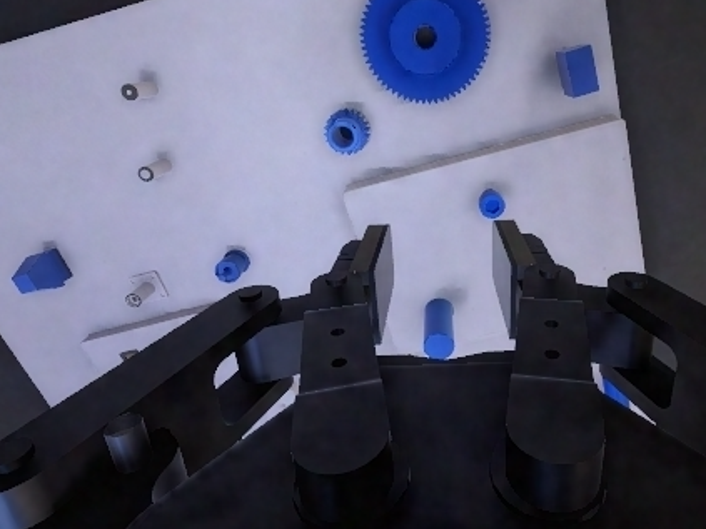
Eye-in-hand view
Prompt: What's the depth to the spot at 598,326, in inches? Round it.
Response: Maybe 4in.

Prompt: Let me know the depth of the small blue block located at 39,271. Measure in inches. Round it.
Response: 12in from the camera.

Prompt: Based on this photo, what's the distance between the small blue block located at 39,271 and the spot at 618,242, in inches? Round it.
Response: roughly 12in

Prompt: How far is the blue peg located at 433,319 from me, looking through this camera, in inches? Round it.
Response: The blue peg located at 433,319 sits about 10in away.

